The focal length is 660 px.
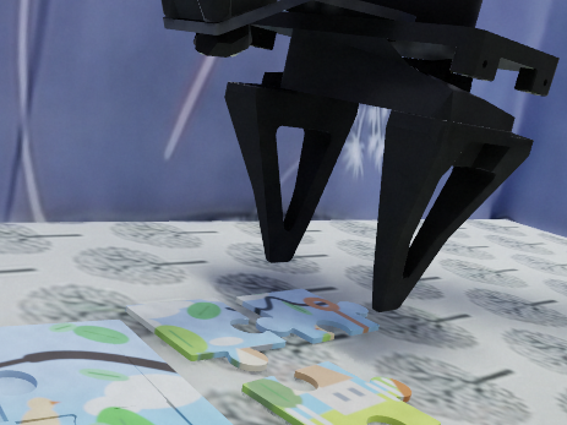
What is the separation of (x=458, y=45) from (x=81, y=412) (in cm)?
15.0

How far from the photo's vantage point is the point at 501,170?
0.834ft

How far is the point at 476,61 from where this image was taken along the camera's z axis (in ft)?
0.691

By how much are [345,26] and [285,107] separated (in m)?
0.049

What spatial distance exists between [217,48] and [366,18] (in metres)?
0.060

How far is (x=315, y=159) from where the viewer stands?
303mm

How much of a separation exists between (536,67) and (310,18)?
0.255 feet

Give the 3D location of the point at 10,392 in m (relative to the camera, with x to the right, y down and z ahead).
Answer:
(-0.069, 0.046, 0.157)

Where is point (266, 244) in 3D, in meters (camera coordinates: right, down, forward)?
(-0.008, 0.014, 0.289)

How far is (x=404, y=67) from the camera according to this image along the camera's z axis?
8.82 inches

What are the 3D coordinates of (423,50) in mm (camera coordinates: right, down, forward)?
(48, -57, 247)

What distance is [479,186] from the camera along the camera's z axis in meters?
0.257

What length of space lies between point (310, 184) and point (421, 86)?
0.091m

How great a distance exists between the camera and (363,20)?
0.756 ft

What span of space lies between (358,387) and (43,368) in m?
0.097

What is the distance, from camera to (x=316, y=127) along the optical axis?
292 millimetres

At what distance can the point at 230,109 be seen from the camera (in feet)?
0.897

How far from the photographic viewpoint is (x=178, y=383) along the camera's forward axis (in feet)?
0.587
